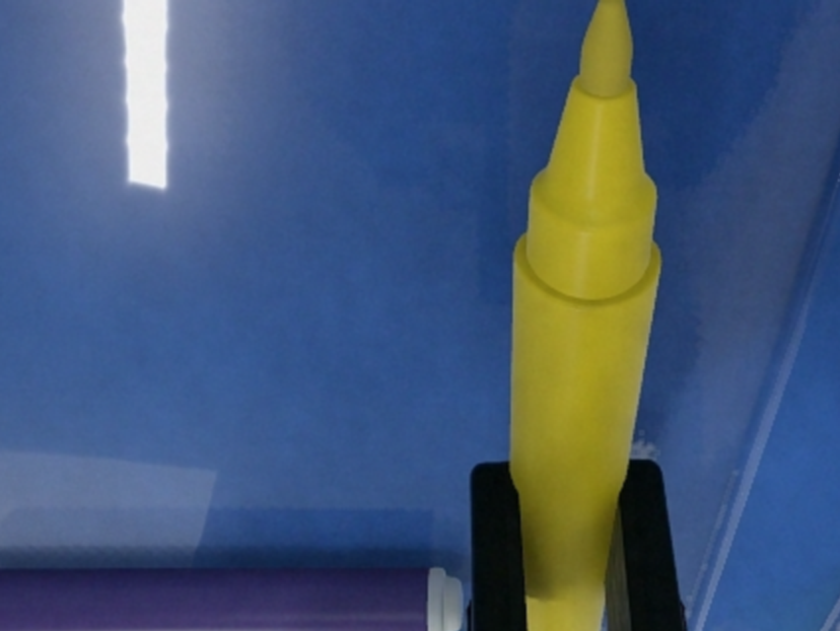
<question>How far is the purple pen near (x=46, y=594) laterally from where the fingertips are?</question>
<answer>Left: 101 millimetres</answer>
